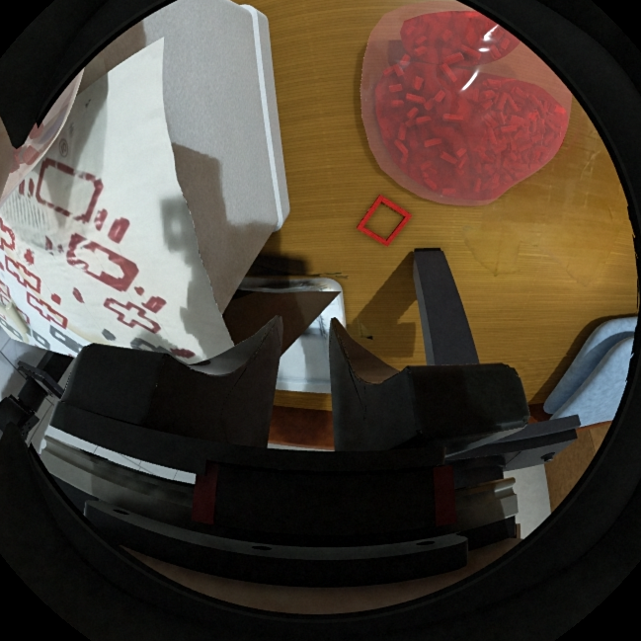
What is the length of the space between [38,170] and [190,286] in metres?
0.125

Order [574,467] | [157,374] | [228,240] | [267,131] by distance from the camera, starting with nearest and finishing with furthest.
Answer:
[157,374] < [228,240] < [267,131] < [574,467]

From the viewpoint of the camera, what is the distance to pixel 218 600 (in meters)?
0.009

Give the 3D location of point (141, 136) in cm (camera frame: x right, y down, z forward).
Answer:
(-6.7, -6.8, 7.4)

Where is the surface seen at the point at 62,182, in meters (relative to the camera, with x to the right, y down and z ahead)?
(-0.136, -0.070, 0.089)

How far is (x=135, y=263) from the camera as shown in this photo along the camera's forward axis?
120mm

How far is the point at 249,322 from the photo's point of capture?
36.7 centimetres

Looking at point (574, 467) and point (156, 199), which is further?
point (574, 467)

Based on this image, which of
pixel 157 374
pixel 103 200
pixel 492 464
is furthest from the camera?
pixel 492 464

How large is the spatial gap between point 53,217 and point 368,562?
20.5 cm

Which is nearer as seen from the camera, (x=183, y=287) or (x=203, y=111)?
(x=183, y=287)

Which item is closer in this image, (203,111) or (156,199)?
(156,199)

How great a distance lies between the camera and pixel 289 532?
25 mm

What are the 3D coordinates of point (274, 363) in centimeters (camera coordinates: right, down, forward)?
(-2.1, 2.0, 12.8)

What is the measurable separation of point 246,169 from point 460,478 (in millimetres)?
372

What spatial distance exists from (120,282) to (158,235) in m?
0.058

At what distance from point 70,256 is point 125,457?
0.986 metres

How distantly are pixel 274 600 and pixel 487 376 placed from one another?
3.7cm

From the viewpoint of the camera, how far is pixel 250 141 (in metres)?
0.271

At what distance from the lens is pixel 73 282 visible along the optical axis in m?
0.145

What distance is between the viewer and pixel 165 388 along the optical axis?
3.6cm

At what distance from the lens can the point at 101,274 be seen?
0.436 feet

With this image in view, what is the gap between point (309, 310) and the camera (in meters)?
0.382
